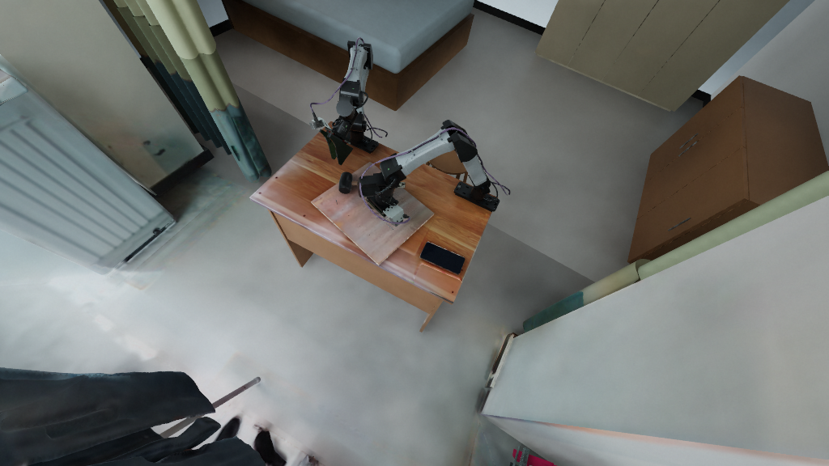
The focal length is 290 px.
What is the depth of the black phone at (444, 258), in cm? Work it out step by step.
True size ≈ 16.4 cm
Edge pixels: (422, 249), (462, 266)
Apparent size = √((462 - 422)² + (266 - 249)²) = 43 px
Distance from the camera = focal length × true size / apparent size = 290 × 16.4 / 43 = 110.6 cm
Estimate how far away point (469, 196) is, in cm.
126.7
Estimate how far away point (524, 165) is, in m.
2.452
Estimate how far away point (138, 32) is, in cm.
147.5
